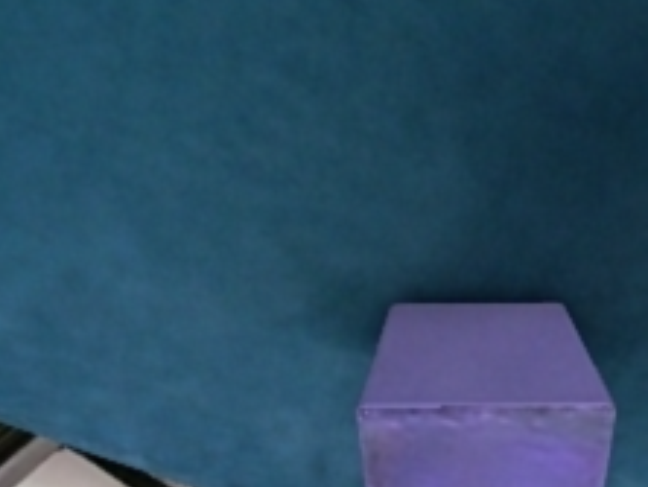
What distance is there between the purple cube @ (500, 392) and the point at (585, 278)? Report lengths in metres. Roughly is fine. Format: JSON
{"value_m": 0.08}

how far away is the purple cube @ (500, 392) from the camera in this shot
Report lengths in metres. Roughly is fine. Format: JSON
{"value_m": 0.12}

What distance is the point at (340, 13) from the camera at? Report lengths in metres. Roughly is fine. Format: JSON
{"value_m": 0.17}

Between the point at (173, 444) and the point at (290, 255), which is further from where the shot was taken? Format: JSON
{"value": "point at (173, 444)"}

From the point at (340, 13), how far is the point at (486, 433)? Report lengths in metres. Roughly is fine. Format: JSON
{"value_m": 0.14}

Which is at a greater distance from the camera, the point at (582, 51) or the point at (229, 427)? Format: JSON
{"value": "point at (229, 427)"}

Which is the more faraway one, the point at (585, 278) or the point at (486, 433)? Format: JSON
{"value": "point at (585, 278)"}

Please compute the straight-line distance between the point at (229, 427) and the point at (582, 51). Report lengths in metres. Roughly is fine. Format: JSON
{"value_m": 0.21}

